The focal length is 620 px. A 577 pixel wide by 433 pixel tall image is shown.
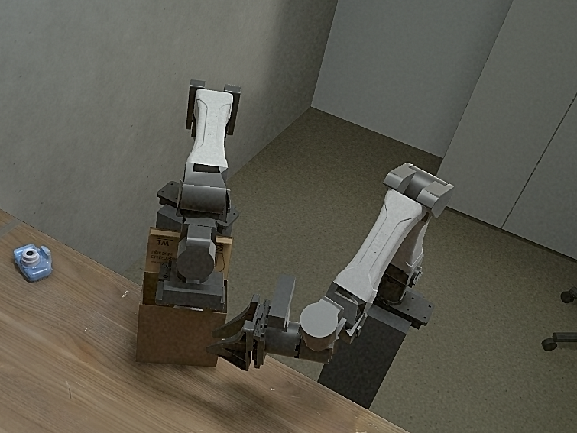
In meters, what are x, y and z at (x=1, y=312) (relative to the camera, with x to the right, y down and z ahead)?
(-0.546, 0.183, 1.148)

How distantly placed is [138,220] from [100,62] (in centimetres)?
78.7

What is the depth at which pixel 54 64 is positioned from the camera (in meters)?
1.58

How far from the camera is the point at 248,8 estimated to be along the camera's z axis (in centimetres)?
246.4

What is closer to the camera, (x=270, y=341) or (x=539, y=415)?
(x=270, y=341)

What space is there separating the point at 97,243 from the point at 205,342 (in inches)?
47.52

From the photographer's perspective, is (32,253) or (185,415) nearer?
(185,415)

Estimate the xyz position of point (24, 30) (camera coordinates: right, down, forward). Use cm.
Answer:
(-62.1, -43.6, 143.3)

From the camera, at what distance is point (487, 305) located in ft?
9.02

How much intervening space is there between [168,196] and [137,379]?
51.6cm

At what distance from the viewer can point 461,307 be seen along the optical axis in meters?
2.71

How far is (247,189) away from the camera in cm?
305.0

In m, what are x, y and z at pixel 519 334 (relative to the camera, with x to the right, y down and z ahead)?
(0.978, 0.504, 2.650)

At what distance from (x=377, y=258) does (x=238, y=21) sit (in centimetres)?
168.8

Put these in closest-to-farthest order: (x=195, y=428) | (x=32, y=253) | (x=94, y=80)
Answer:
(x=195, y=428) < (x=32, y=253) < (x=94, y=80)

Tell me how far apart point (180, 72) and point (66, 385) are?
138.9 centimetres

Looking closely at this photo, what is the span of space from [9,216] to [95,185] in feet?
2.17

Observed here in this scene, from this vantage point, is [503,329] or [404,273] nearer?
[404,273]

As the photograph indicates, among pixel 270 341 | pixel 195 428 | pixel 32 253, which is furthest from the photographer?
pixel 32 253

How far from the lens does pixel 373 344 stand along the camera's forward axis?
1.38 m

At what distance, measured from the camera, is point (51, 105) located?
1.63 m

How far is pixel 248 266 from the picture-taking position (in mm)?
2636

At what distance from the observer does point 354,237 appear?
2930 mm
